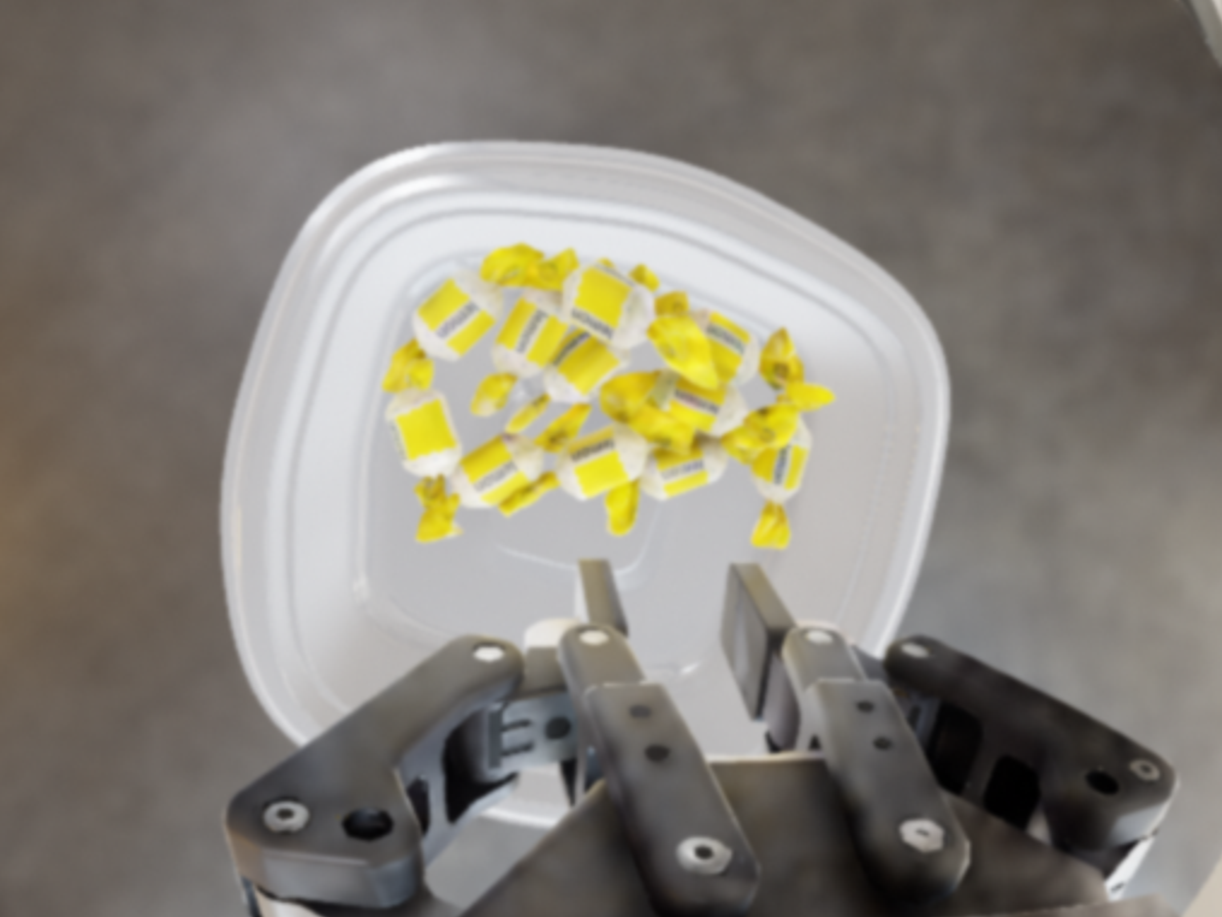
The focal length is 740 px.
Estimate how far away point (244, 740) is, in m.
0.248
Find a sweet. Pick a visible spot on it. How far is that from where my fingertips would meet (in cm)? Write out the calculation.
Where the fingertips would meet: pixel (665, 598), depth ≈ 17.1 cm
Sweet: pixel (710, 460), depth ≈ 20.8 cm
Ahead = object depth - fingertip depth = 20.8 - 17.1 = 3.7 cm
Right of the fingertips ≈ 1.9 cm
Down from the fingertips ≈ -3.4 cm
Total distance = √(ahead² + right² + down²) = √(3.7² + 1.9² + (-3.4)²) = 5.4 cm
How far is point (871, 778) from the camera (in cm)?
8.0
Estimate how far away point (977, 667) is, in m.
0.111
